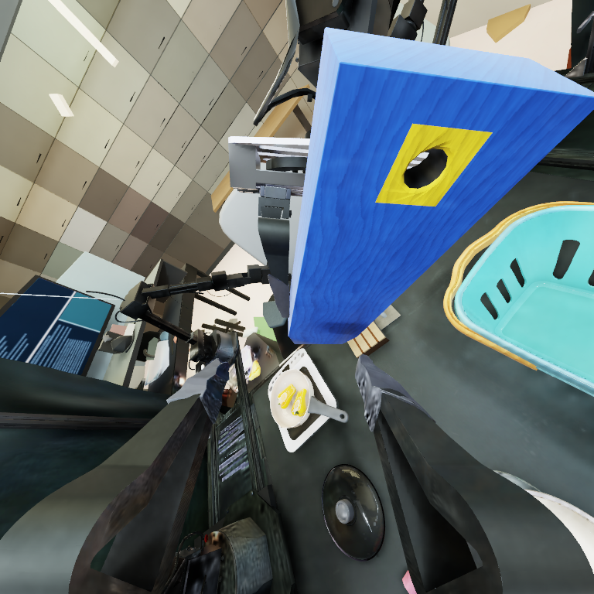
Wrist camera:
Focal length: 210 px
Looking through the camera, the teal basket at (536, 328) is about 30.0 cm away.
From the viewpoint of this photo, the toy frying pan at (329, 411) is 38.0 cm away.
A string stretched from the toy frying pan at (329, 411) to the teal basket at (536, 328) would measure 33.8 cm.
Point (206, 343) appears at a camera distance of 72.2 cm.
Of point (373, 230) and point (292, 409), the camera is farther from point (292, 409).
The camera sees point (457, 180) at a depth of 6.3 cm.
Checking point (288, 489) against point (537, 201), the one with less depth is point (537, 201).
